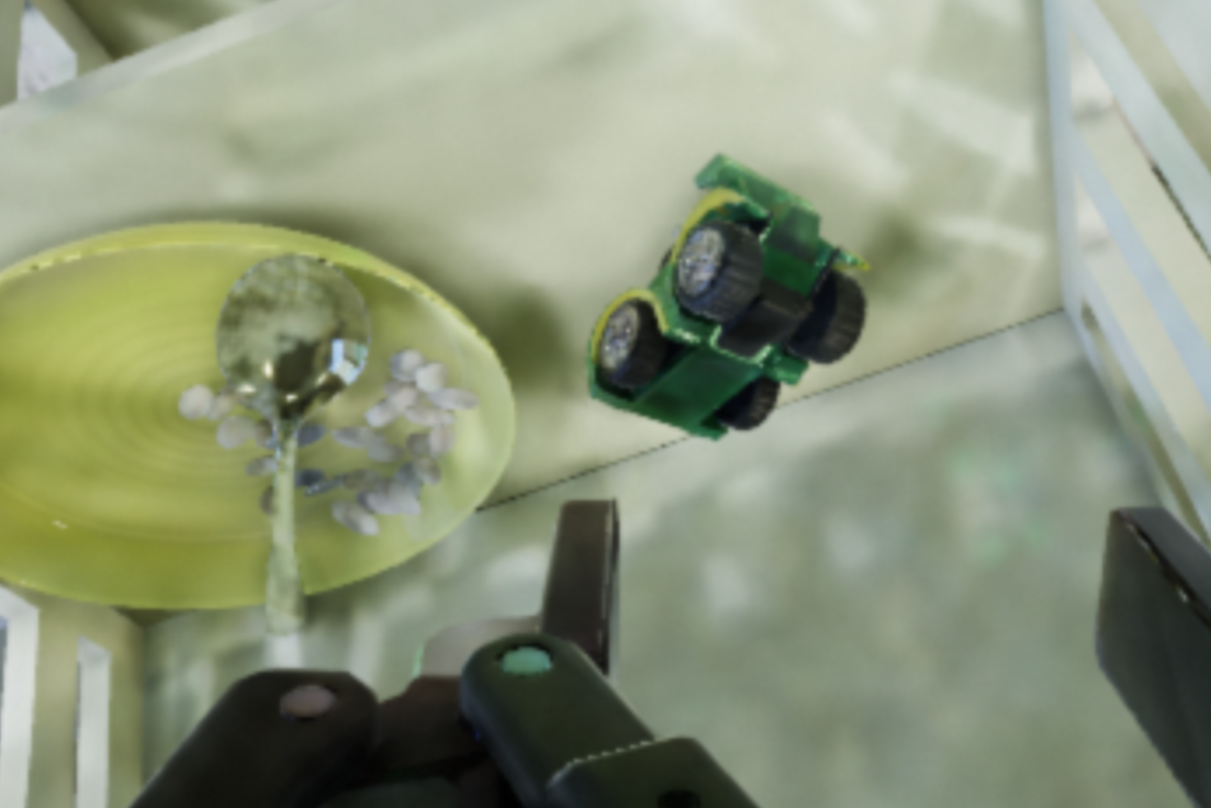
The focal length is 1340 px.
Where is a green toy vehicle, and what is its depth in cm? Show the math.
Location: (701, 330)
Edges: (664, 423), (811, 205)
Apparent span = √((811 − 664)² + (423 − 205)²) = 263 px
Real span ≈ 8.1 cm
Distance = focal length × real span ÷ apparent span = 1340 × 8.1 ÷ 263 = 41.3 cm
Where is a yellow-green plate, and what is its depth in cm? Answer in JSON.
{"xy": [141, 515], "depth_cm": 45.6}
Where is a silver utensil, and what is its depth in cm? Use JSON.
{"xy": [288, 306], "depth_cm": 38.6}
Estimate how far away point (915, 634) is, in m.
0.43
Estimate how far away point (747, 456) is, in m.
0.48
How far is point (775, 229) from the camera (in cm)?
37.7
